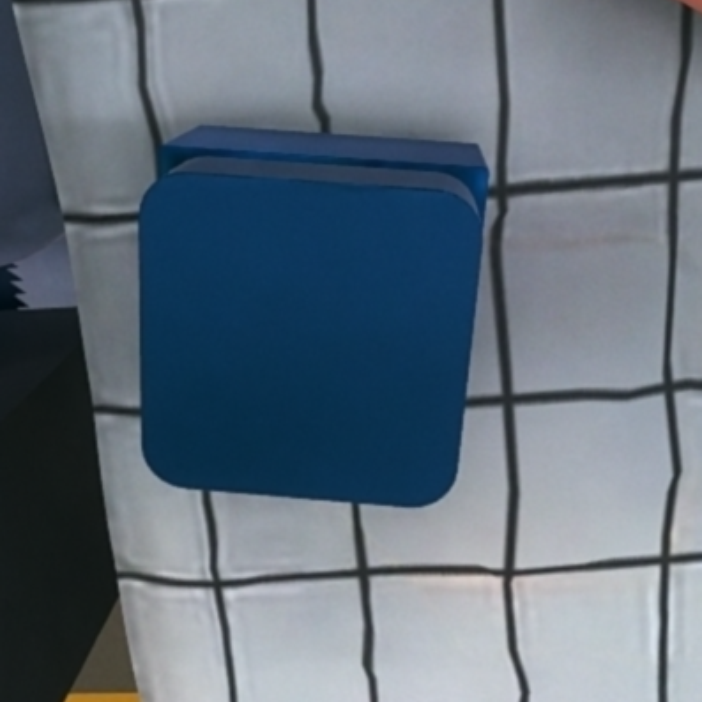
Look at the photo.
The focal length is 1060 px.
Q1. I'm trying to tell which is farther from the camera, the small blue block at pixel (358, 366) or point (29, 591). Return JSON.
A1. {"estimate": "point (29, 591)"}

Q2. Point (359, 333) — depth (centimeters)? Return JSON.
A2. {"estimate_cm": 18.6}

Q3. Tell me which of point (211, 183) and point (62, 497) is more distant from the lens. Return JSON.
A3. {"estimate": "point (62, 497)"}

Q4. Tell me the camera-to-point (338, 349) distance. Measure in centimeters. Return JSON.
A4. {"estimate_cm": 18.7}

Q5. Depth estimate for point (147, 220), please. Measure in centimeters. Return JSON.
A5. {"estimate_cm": 18.3}

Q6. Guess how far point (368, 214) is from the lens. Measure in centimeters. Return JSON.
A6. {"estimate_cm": 18.0}

